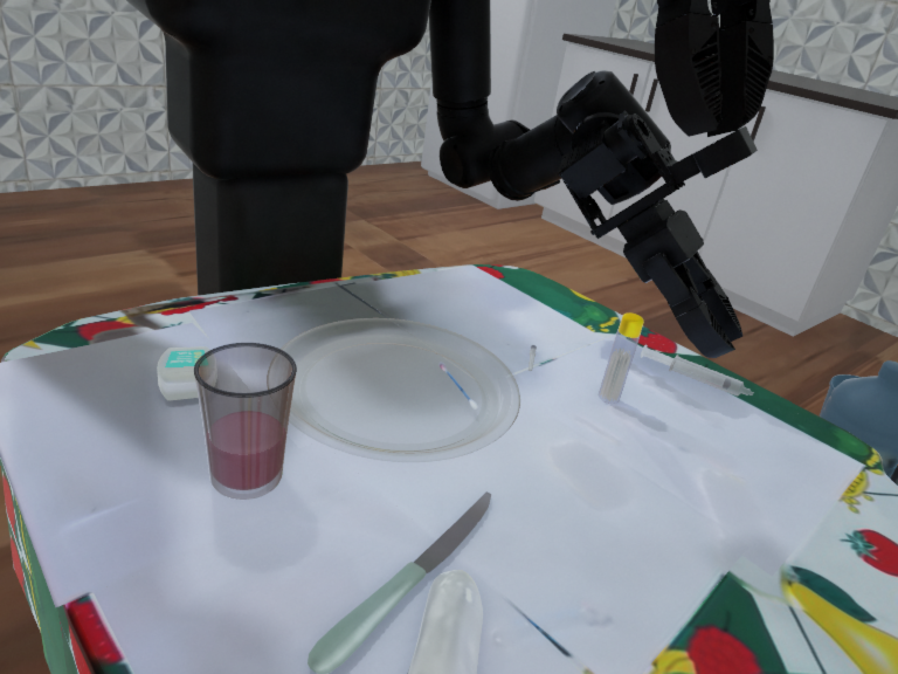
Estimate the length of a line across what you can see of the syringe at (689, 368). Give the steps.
True span: about 12.5 cm
Endpoints: (642, 350), (753, 393)
Span in pixels = sqrt((753 - 642)^2 + (393 - 350)^2) = 119 px
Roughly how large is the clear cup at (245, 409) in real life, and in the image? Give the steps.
True span: about 11.4 cm
Endpoints: (245, 343), (245, 499)
Span in pixels = 499 - 343 = 156 px
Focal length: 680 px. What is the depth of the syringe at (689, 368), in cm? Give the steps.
Distance = focal length * true span / span in pixels = 680 * 12.5 / 119 = 71.4 cm
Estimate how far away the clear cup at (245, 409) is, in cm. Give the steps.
Distance = focal length * true span / span in pixels = 680 * 11.4 / 156 = 49.7 cm
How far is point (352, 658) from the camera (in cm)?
40.2
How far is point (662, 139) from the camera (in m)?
0.777
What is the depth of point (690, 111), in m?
0.394
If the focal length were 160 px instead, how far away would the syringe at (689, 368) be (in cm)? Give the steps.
Distance = focal length * true span / span in pixels = 160 * 12.5 / 119 = 16.8 cm
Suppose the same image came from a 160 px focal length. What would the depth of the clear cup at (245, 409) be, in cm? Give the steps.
Distance = focal length * true span / span in pixels = 160 * 11.4 / 156 = 11.7 cm
